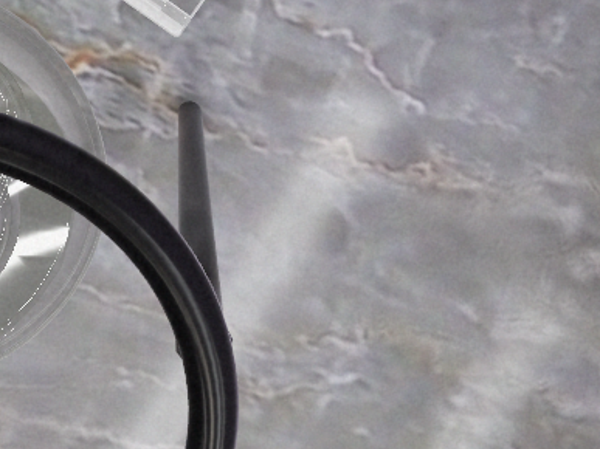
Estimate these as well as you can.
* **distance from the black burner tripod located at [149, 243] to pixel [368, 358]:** 173 mm.
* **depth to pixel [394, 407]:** 292 mm.
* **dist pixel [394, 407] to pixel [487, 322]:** 35 mm.
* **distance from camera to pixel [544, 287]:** 295 mm.
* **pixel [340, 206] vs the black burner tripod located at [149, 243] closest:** The black burner tripod located at [149, 243].
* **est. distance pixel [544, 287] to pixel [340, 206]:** 68 mm.
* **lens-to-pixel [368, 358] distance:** 284 mm.
